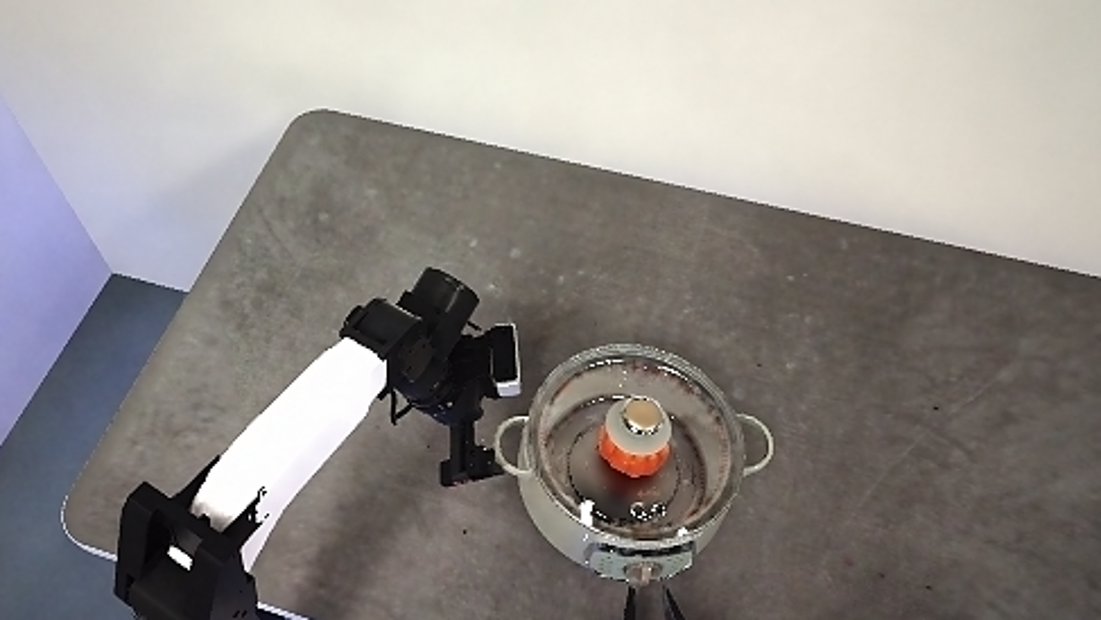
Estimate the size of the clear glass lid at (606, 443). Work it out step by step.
True size ≈ 23.4 cm
Endpoints: (527, 443), (743, 443)
Size in the image = 743 - 527 = 216 px
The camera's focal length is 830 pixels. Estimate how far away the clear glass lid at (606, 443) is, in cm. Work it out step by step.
Distance from the camera = focal length × true size / size in the image = 830 × 23.4 / 216 = 89.9 cm
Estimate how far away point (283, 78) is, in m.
1.361
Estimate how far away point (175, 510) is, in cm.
55.0
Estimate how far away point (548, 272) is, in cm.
120.2
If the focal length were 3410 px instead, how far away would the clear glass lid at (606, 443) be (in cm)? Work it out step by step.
Distance from the camera = focal length × true size / size in the image = 3410 × 23.4 / 216 = 369.4 cm
